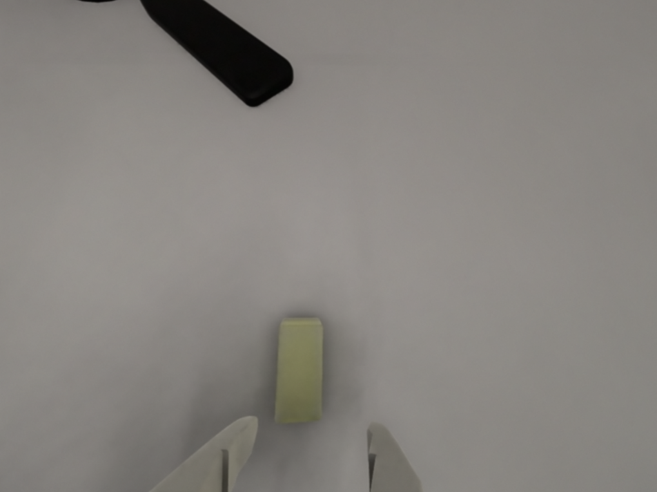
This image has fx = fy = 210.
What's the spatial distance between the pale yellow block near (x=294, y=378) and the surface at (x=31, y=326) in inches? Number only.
5.0

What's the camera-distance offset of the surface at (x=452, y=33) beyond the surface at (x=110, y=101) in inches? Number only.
1.6

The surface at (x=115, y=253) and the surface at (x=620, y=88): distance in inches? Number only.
15.1

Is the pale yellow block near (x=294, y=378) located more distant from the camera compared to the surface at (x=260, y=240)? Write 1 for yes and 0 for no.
0

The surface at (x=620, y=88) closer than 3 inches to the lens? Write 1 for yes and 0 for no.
0

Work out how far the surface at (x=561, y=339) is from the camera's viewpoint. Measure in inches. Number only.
5.3

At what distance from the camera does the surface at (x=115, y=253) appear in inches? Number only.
4.3

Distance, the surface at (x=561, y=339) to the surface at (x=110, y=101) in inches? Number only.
12.1

